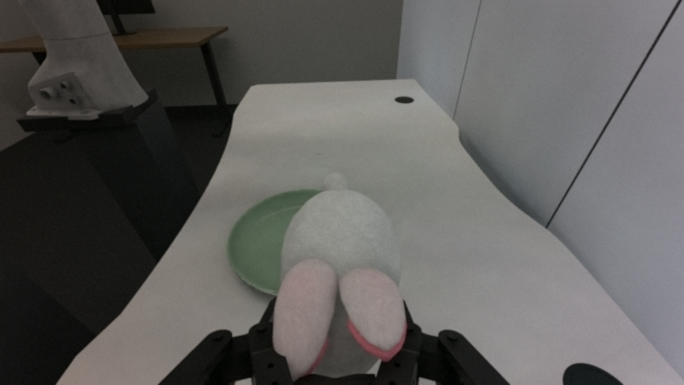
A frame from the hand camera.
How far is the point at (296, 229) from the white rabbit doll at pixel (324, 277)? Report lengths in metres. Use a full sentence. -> The direct distance between the point at (296, 229) and the white rabbit doll at pixel (324, 277) works out to 0.046 m.
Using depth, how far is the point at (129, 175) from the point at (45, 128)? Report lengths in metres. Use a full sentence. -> From the point at (129, 175) to the point at (45, 128) it is 0.168 m.
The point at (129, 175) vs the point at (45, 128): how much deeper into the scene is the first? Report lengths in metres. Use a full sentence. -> Relative to the camera, the point at (129, 175) is deeper than the point at (45, 128) by 0.103 m.
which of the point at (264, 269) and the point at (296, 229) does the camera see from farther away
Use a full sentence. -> Of the point at (264, 269) and the point at (296, 229), the one sitting further away is the point at (264, 269).
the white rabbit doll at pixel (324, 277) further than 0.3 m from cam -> no
